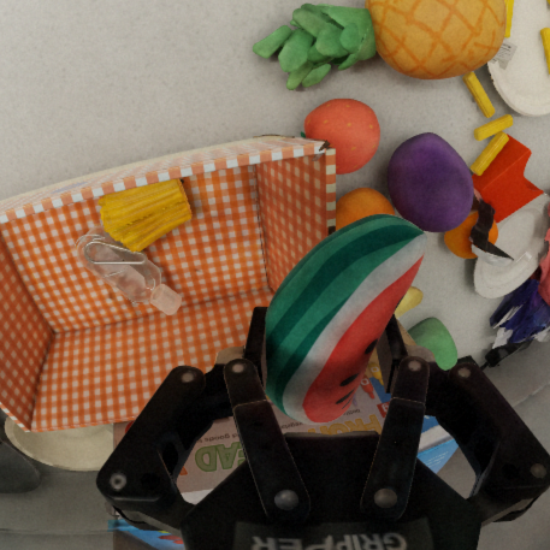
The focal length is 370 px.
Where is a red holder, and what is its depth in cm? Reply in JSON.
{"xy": [509, 182], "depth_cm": 32.7}
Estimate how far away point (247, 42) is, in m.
0.223
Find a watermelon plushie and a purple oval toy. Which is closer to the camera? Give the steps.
Watermelon plushie: at (350, 272), depth ~ 13.0 cm
Purple oval toy: at (433, 165), depth ~ 25.4 cm
Compare the depths: 13.0 < 25.4
Closer to the camera: watermelon plushie
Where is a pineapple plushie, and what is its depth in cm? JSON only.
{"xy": [457, 1], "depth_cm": 17.2}
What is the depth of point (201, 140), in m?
0.250
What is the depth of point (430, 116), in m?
0.298
